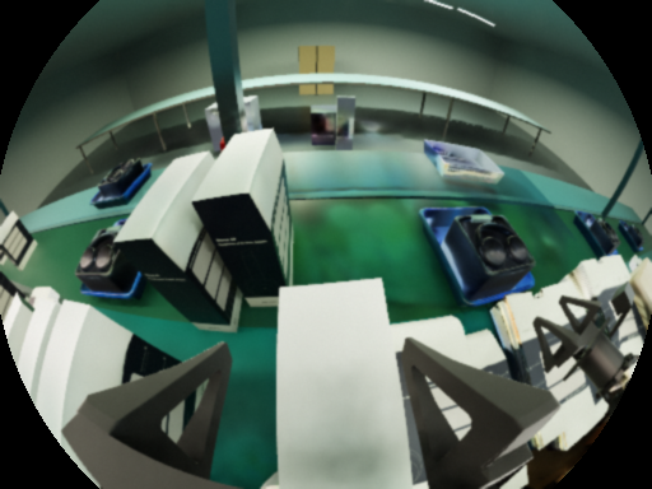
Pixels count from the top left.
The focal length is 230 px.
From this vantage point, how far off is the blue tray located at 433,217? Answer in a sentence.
The range from the camera to the blue tray located at 433,217 is 63.9 cm.

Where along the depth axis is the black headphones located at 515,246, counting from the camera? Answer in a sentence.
Measured from the camera, the black headphones located at 515,246 are 42.7 cm away.

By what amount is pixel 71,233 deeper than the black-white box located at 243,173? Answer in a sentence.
Relative to the camera, pixel 71,233 is deeper than the black-white box located at 243,173 by 36.5 cm.

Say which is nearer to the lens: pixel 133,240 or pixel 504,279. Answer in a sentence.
In the comparison between pixel 133,240 and pixel 504,279, the closer to the camera is pixel 133,240.

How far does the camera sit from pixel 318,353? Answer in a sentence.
The camera's distance to pixel 318,353 comes out to 14.5 cm.

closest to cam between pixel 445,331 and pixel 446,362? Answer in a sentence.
When pixel 445,331 and pixel 446,362 are compared by distance to the camera, the closer is pixel 446,362.

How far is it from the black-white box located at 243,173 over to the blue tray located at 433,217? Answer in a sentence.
The actual distance between the black-white box located at 243,173 and the blue tray located at 433,217 is close to 55.8 cm.

